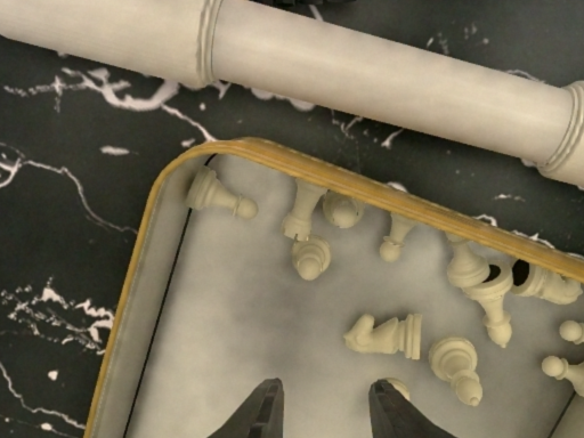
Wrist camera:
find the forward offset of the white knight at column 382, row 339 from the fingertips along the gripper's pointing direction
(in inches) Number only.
1.8
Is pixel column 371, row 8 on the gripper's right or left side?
right
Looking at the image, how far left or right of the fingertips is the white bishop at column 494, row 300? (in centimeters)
6.6 to the right
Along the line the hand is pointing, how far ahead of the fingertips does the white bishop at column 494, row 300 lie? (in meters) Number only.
0.048
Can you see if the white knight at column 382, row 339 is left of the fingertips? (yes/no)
No
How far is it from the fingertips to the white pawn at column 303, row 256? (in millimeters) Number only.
57
